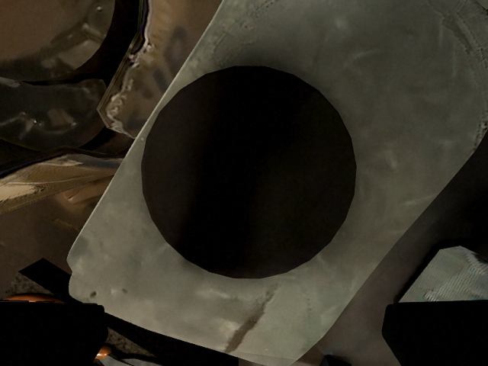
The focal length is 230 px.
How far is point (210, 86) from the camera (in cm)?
9.0
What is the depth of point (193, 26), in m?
0.26
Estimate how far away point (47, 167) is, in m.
0.21
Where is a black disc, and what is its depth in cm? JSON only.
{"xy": [209, 152], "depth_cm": 9.3}
